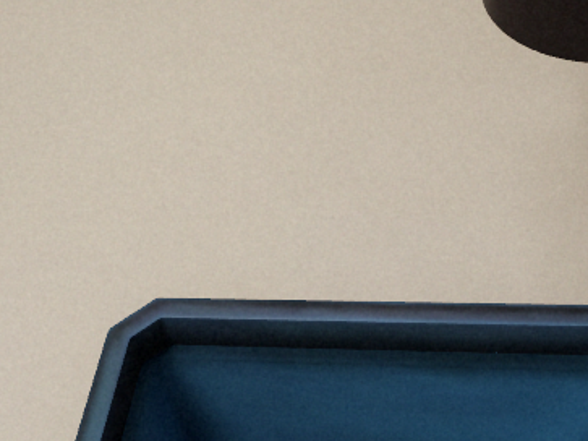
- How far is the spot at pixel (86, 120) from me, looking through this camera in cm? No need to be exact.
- 41 cm
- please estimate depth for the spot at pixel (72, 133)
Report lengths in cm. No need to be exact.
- 40 cm
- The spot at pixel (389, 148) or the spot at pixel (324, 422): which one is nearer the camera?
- the spot at pixel (324, 422)
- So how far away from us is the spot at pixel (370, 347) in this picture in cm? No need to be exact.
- 27 cm
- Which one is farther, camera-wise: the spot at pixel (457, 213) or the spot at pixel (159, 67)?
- the spot at pixel (159, 67)
